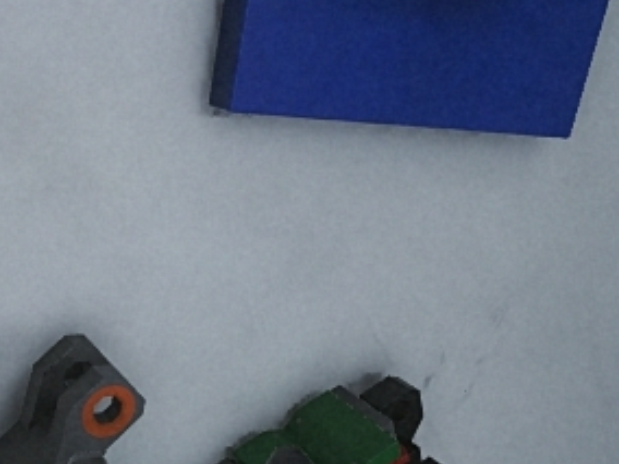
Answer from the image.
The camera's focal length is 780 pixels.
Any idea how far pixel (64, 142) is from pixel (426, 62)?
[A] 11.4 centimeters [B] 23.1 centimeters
A
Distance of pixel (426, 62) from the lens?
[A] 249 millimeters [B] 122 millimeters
A
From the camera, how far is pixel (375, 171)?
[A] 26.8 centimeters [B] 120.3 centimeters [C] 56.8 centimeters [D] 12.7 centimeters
A
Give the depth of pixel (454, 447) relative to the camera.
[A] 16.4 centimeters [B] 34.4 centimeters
B
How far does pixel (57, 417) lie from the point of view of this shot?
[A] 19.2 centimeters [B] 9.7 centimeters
A
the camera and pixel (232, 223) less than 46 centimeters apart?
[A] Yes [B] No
A
